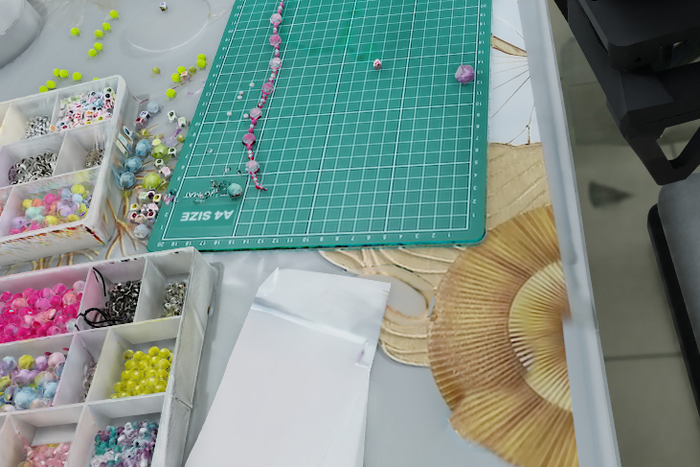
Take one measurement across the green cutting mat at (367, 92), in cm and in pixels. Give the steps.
Real size: about 21.8 cm
Endpoints: (200, 98), (490, 88)
Size in pixels = sqrt((490 - 200)^2 + (98 - 88)^2) = 290 px
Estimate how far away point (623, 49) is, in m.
0.28
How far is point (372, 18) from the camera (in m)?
0.57
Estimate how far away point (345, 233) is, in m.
0.45
